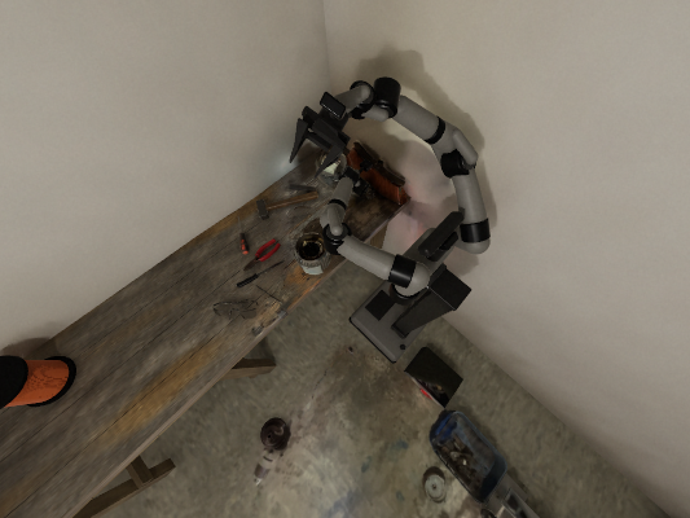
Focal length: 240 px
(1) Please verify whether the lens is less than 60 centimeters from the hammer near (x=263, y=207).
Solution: no
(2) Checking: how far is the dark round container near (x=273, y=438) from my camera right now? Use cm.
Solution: 170.3
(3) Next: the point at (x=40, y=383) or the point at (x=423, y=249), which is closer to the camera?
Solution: point at (x=423, y=249)
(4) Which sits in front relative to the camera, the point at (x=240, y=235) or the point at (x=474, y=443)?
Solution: point at (x=240, y=235)
